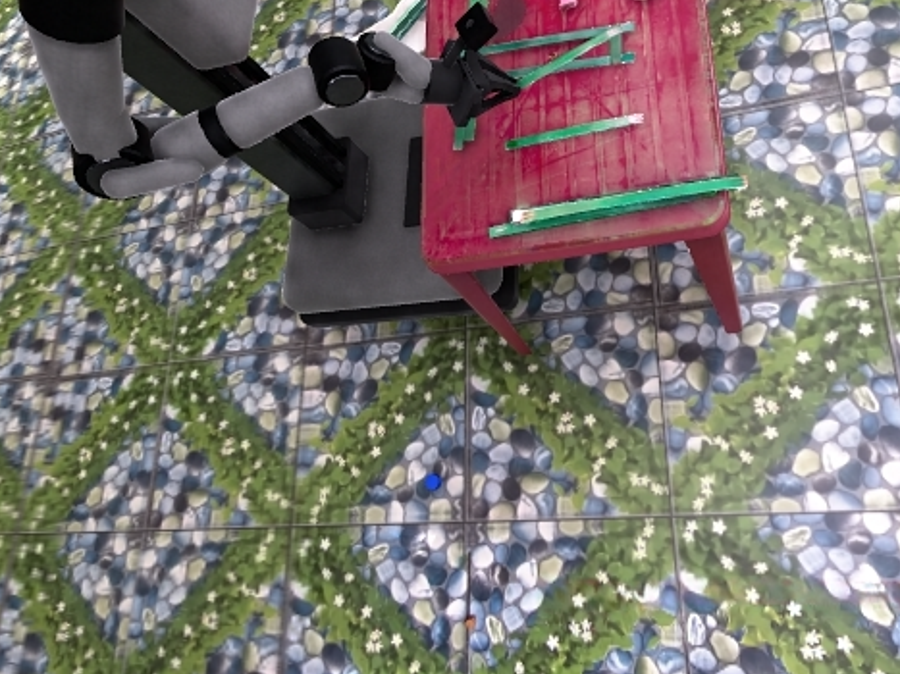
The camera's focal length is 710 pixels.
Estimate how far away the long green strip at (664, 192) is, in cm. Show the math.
Actual size ≈ 29.3 cm
Edge pixels: (520, 216), (745, 180)
Size in pixels = √((745 - 520)² + (216 - 180)²) = 228 px
Distance from the camera = focal length × actual size / size in pixels = 710 × 29.3 / 228 = 91.2 cm
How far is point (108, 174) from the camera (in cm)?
81.0
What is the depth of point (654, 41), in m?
1.00
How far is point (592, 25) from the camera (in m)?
1.04
